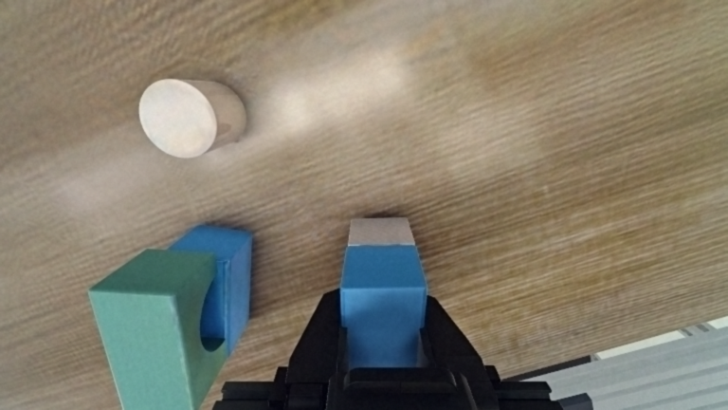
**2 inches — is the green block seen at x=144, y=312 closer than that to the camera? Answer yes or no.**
No

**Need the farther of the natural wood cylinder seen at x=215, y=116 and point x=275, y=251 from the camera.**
point x=275, y=251

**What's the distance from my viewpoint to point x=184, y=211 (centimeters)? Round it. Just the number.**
16

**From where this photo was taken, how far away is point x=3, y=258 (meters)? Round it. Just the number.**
0.17

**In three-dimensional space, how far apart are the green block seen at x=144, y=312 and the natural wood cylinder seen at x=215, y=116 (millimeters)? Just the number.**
75

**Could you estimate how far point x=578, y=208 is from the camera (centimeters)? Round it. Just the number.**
16

